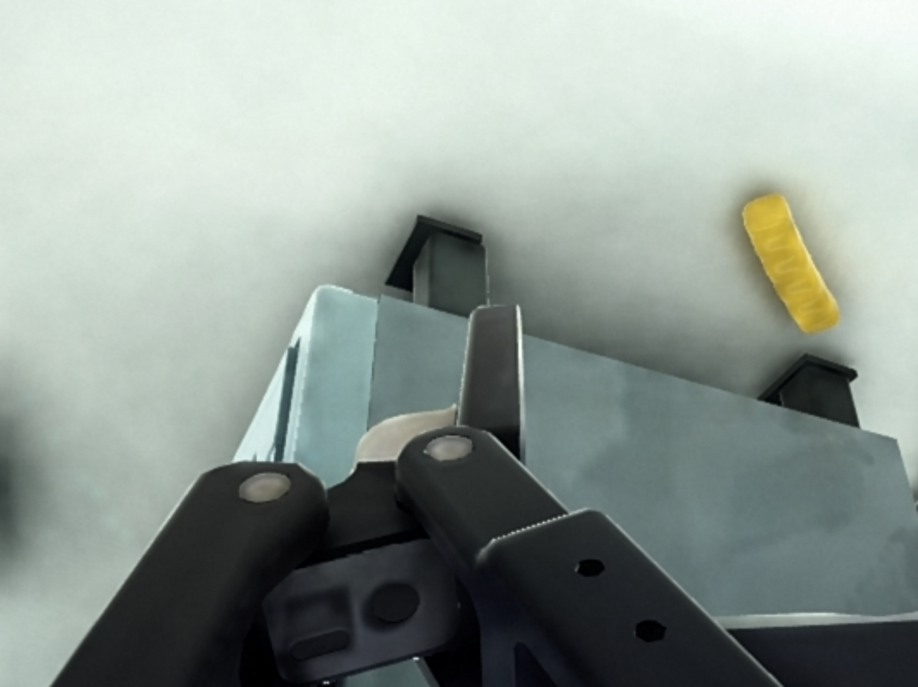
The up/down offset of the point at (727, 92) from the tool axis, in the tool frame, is 0.7 cm up.
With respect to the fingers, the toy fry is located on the right.
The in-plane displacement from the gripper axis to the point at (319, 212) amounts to 8.7 cm left and 3.0 cm down.
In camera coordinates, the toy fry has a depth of 32.3 cm.
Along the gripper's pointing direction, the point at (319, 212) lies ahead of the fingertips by 14.1 cm.
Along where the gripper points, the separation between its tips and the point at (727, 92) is 12.5 cm.
